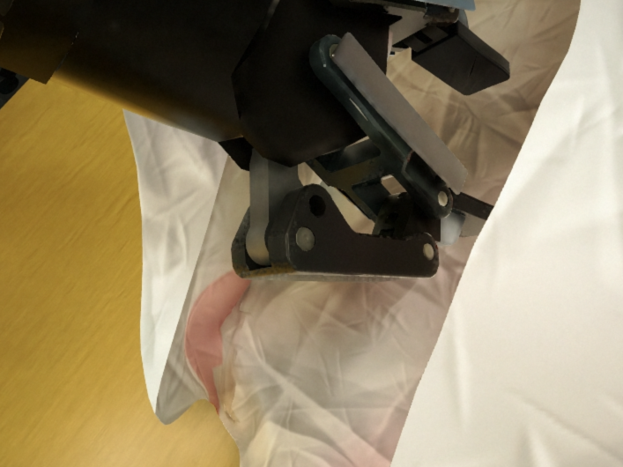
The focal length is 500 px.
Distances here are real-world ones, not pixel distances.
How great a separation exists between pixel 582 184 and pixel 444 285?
15.8 cm

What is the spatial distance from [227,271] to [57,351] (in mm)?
123

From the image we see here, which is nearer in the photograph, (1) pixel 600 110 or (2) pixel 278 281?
(1) pixel 600 110

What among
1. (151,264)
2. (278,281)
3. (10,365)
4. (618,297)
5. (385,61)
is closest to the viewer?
(618,297)

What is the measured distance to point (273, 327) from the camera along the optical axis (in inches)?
10.07

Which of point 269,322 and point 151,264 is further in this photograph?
point 269,322

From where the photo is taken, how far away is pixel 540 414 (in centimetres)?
8.4

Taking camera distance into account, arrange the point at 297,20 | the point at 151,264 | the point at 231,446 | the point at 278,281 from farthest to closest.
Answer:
1. the point at 278,281
2. the point at 231,446
3. the point at 151,264
4. the point at 297,20

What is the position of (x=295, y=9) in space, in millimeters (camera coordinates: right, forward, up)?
(-4, 133, 59)

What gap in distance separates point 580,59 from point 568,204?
1.19 inches

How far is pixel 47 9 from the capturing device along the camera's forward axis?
91 millimetres

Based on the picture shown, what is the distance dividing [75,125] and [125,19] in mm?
313

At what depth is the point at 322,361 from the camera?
245mm

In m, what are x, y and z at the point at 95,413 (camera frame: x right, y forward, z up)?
(-0.114, 0.264, -0.095)

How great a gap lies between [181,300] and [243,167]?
0.07 m

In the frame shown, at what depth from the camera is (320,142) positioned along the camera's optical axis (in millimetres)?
134

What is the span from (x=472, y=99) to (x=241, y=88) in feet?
0.66

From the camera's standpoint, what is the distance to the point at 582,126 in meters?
0.10

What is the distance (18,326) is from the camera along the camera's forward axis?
30.1cm

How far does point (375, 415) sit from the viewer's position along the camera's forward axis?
22.7cm

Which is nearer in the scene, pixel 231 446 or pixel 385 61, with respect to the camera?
pixel 385 61

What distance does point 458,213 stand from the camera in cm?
17.4

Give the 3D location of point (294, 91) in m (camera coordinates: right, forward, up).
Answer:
(-0.004, 0.129, 0.036)
